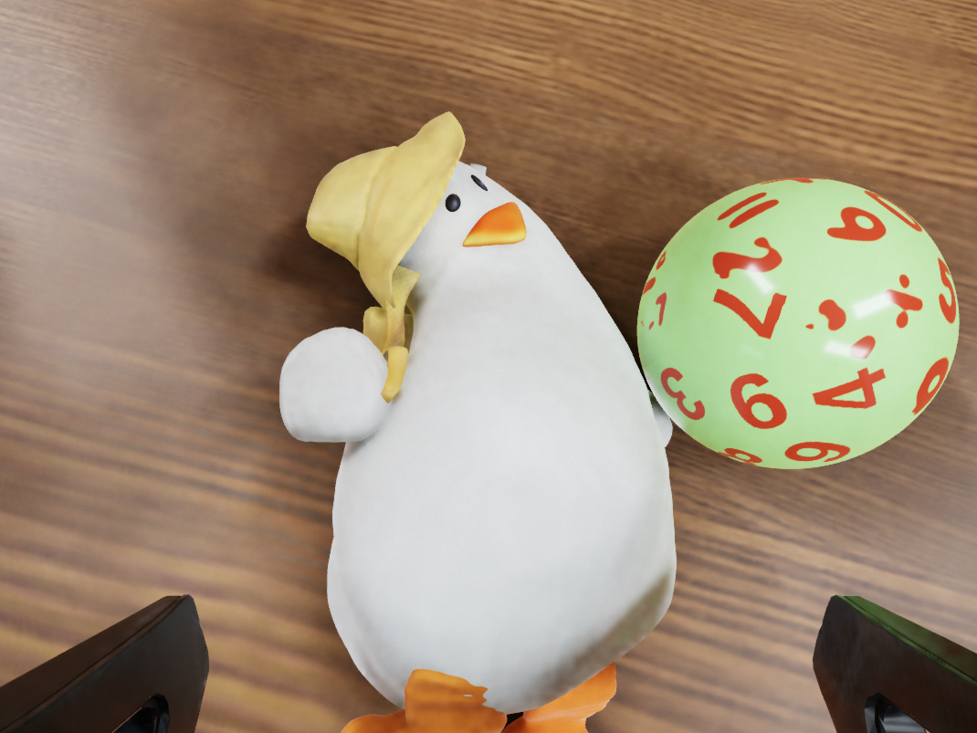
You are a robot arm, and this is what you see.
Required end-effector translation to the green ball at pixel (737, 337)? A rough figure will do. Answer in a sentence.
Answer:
To land the fingertips on the green ball at pixel (737, 337), translate the gripper 2 in right, 1 in up and 2 in forward.
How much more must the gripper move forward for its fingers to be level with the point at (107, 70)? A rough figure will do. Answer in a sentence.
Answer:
The point at (107, 70) lies ahead of the gripper tips, along the gripper axis, by 6 in.
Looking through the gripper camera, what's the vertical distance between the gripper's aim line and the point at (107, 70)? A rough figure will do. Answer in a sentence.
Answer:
To line the gripper up with the point at (107, 70) in its own frame, it must move 3 in up.
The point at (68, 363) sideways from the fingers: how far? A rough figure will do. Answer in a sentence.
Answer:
Measured sideways from the fingers, the position of the point at (68, 363) is 5 in left.
